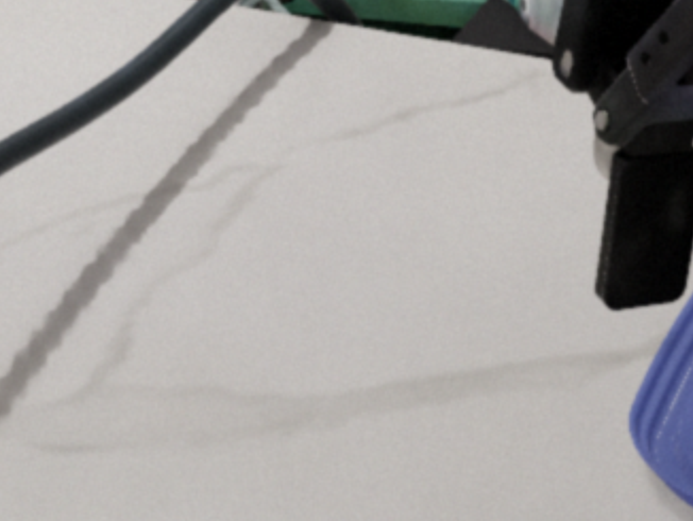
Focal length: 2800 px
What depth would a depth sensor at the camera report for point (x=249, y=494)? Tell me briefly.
I'd estimate 69.1 centimeters.

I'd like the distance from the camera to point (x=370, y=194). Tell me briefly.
81.8 centimeters or so.

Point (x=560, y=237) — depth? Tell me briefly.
Maybe 78.6 centimeters.

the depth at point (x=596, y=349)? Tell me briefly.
73.3 centimeters, roughly.

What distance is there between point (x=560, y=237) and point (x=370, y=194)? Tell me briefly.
Around 6.3 centimeters, point to point.

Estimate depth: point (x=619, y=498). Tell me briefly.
It's roughly 67.4 centimeters from the lens.

